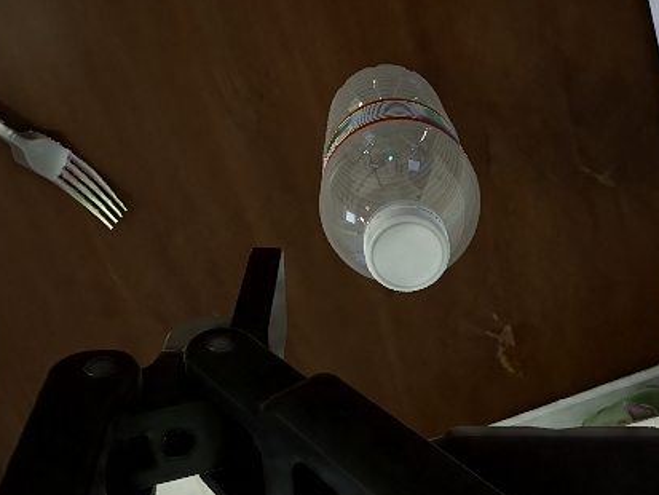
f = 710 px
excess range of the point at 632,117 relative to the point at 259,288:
271 millimetres.
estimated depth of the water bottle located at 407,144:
254 millimetres.
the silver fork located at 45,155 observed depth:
422 millimetres.
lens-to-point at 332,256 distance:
449 millimetres.
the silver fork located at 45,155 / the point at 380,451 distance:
388 millimetres.
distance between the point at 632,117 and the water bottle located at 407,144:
215 millimetres.
